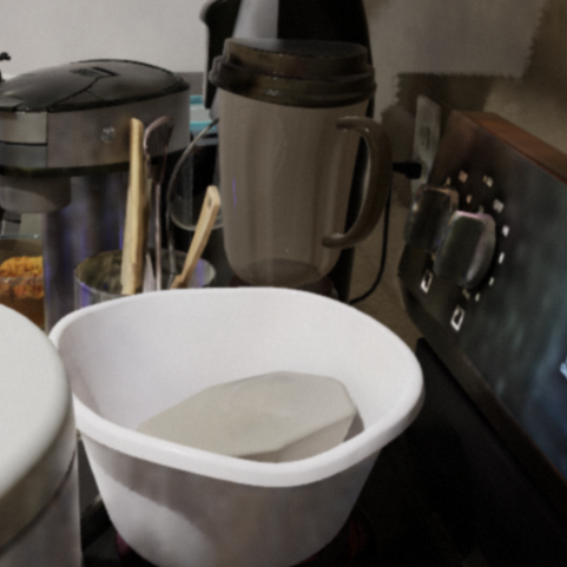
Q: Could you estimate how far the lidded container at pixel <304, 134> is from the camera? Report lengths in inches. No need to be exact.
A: 36in
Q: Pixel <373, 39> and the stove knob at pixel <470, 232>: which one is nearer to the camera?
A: the stove knob at pixel <470, 232>
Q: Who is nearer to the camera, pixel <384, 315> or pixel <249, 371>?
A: pixel <249, 371>
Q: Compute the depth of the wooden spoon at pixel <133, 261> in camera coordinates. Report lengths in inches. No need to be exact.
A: 38in
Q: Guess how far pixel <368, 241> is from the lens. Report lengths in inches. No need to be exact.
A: 60in
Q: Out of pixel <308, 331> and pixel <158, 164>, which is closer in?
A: pixel <308, 331>
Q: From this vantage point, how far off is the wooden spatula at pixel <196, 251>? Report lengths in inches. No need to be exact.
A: 35in
